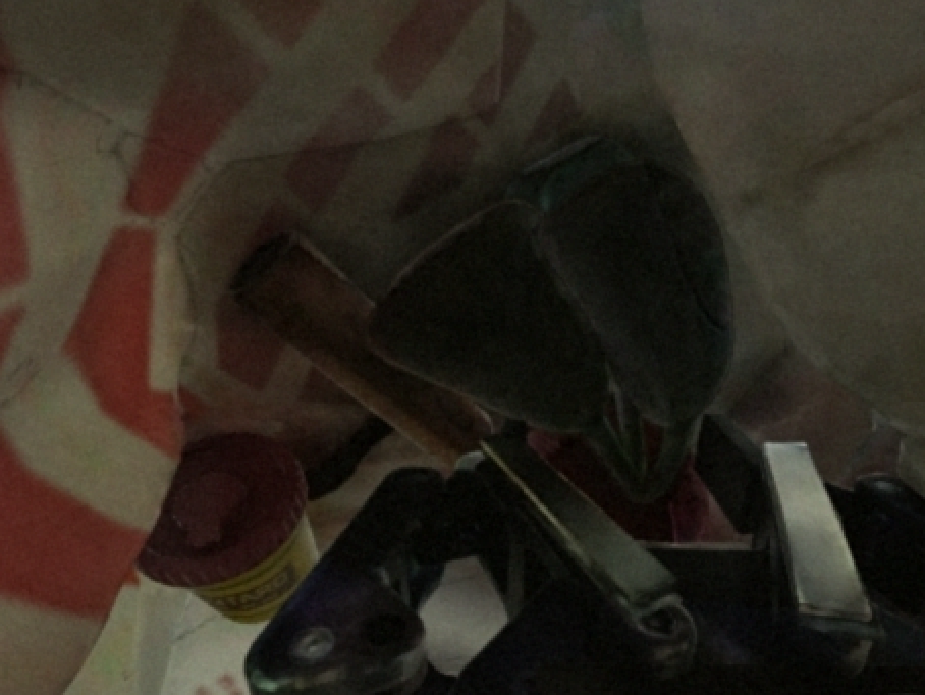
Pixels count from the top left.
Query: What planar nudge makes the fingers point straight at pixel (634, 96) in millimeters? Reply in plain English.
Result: Go 2mm right and 102mm up.
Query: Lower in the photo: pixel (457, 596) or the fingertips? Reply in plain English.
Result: In the photo, pixel (457, 596) appears lower than the fingertips.
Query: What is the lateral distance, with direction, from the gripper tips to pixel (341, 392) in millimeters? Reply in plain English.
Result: Approximately 92mm left.
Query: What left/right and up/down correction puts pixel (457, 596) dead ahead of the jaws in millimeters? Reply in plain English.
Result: Approximately 64mm left and 117mm down.
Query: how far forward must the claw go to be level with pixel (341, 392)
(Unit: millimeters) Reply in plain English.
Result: Still 6mm.
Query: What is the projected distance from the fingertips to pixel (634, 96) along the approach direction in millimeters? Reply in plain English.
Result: It's 8mm.
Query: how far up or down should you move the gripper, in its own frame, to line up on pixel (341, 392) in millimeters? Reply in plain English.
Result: Move 13mm up.
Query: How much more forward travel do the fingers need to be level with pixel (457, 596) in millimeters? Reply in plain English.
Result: Something like 49mm.
